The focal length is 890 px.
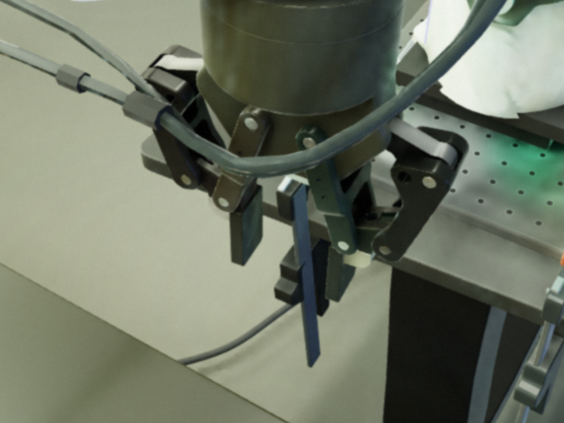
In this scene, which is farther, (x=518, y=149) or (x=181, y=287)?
(x=181, y=287)

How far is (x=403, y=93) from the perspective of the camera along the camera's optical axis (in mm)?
278

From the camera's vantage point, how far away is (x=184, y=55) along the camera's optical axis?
0.38 meters

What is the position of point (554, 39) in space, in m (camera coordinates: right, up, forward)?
(0.217, 0.138, 0.693)

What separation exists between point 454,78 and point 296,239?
19.2cm

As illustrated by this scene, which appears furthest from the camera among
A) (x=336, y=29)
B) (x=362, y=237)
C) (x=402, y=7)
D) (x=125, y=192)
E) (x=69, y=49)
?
(x=69, y=49)

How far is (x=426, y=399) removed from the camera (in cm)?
103.5

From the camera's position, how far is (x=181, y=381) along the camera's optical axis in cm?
75.8

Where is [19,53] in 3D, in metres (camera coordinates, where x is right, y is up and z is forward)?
(-0.103, 0.062, 0.359)

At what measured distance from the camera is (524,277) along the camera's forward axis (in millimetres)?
683

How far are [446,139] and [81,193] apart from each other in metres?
1.67

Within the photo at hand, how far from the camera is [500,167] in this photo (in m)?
0.75

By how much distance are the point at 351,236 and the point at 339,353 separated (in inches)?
50.26

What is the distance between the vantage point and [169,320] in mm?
1700

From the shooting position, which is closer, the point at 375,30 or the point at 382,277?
the point at 375,30

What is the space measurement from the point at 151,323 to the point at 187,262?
0.16 metres

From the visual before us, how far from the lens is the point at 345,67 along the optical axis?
30.2 cm

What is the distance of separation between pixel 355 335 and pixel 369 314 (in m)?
0.06

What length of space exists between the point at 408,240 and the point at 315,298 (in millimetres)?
467

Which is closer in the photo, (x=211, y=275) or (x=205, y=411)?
(x=205, y=411)

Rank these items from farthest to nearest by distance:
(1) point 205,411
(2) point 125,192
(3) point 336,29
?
(2) point 125,192, (1) point 205,411, (3) point 336,29

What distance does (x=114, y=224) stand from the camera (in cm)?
187.6

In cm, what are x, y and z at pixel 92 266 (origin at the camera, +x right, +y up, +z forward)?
(-37.7, -10.9, 180.4)
